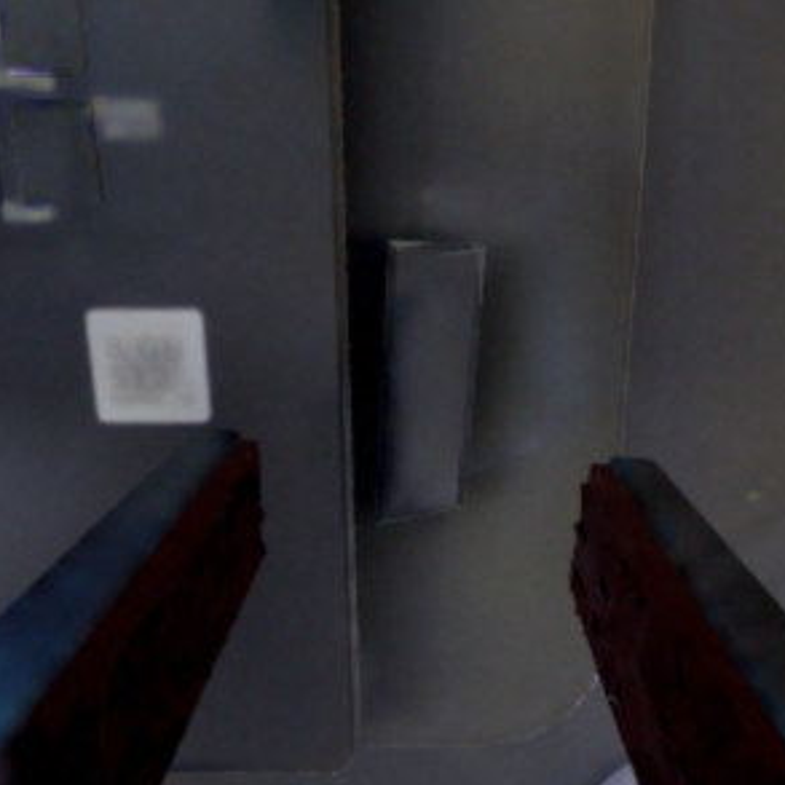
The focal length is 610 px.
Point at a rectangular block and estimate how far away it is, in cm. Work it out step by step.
Position in the image: (440, 312)
Endpoints: (422, 514), (436, 243)
Span in pixels = √((436 − 422)² + (514 − 243)²) = 271 px
True span ≈ 4.8 cm
Depth = focal length × true span / span in pixels = 610 × 4.8 / 271 = 10.8 cm
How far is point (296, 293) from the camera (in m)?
0.098
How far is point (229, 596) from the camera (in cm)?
6.2
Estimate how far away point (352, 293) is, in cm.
11.3
